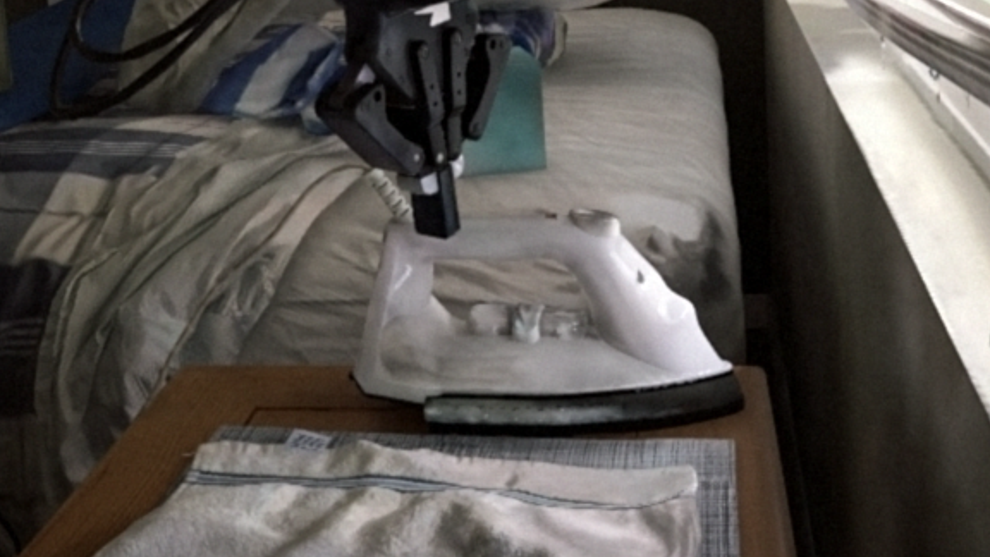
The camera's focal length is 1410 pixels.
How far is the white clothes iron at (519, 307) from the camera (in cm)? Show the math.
Actual span ≈ 20.6 cm
Edges: (369, 299), (695, 318)
Span in pixels = √((695 − 369)² + (318 − 299)²) = 327 px
Depth = focal length × actual span / span in pixels = 1410 × 20.6 / 327 = 88.8 cm
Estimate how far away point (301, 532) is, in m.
0.776
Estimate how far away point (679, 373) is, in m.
0.883
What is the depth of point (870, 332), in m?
1.056
